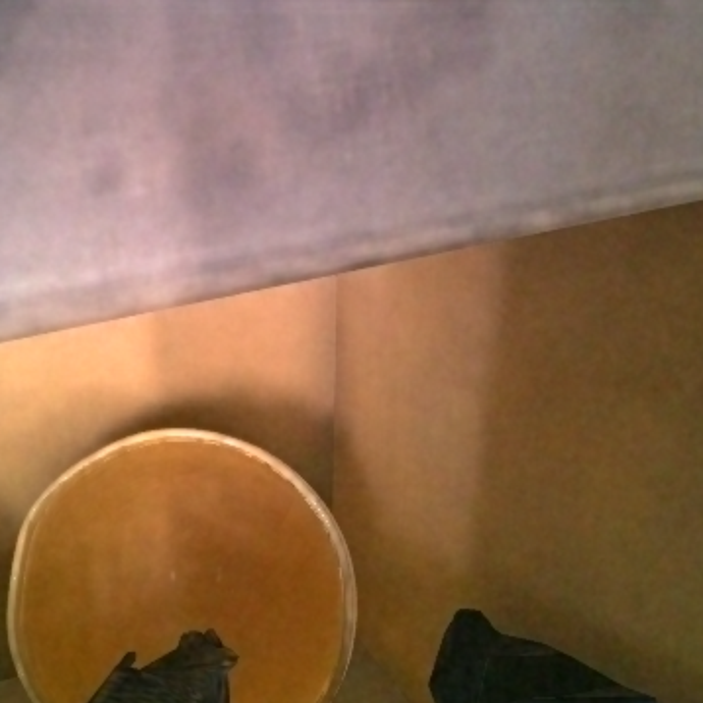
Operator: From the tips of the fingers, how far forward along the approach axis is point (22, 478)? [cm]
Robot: 2.7 cm
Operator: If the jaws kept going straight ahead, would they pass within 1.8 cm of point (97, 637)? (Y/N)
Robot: N
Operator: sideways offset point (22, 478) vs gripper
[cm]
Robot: left by 3.8 cm
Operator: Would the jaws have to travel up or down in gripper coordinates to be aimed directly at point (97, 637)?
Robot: down
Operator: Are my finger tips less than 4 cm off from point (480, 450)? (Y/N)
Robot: Y
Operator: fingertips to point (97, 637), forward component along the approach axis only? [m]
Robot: 0.020 m
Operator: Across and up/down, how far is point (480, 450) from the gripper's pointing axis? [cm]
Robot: right by 1.6 cm / up by 2.2 cm
